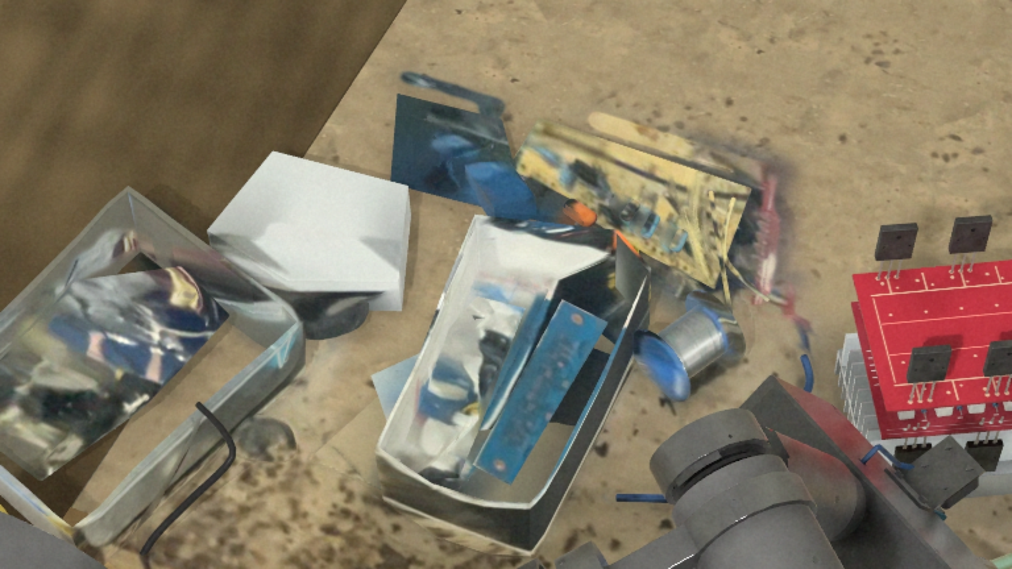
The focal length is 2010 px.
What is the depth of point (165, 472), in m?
1.188
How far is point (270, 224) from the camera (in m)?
1.301
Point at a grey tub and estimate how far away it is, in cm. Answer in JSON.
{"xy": [107, 235], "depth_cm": 129.5}
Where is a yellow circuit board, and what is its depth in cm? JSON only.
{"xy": [651, 214], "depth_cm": 130.4}
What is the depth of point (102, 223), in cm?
128.6
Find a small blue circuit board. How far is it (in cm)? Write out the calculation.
Pixel: (513, 439)
Edges: (518, 381), (559, 404)
Size in pixels = sqrt((559 - 518)**2 + (404 - 381)**2) = 47 px
Actual size ~ 2.9 cm
Distance from the camera = focal length * actual size / size in pixels = 2010 * 2.9 / 47 = 124.0 cm
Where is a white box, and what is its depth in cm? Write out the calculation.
Pixel: (298, 216)
Edges: (222, 211), (406, 258)
Size in pixels = sqrt((406 - 222)**2 + (258 - 211)**2) = 190 px
Actual size ~ 12.8 cm
Distance from the camera = focal length * actual size / size in pixels = 2010 * 12.8 / 190 = 135.4 cm
